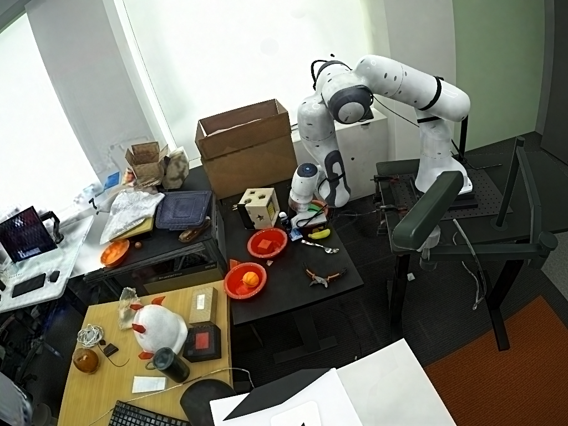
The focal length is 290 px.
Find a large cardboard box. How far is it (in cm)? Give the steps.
Location: (246, 147)
Edge pixels: (201, 161), (291, 135)
Apparent size = sqrt((291 - 201)^2 + (161 - 135)^2) = 94 px
Physical size ≈ 50.4 cm
Distance = focal length * physical size / apparent size = 290 * 50.4 / 94 = 155.5 cm
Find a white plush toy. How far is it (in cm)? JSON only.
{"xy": [152, 336], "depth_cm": 78.4}
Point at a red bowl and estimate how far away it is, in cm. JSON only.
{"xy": [273, 235], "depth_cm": 127.4}
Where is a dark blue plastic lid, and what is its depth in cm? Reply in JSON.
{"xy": [187, 212], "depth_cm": 136.0}
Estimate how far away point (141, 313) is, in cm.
80.5
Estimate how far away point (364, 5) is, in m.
1.655
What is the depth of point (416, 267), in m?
1.823
